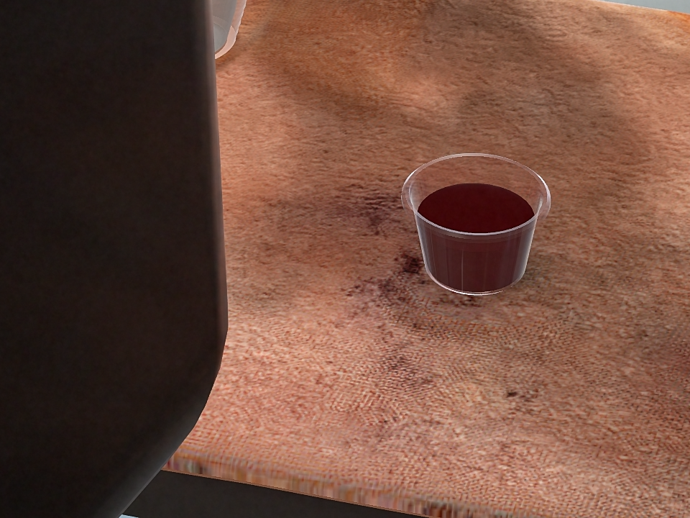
depth of the spot at (666,22): 0.90 meters
distance from camera to the spot at (680,170): 0.82 meters
lens-to-spot at (408,399) distance: 0.73 meters
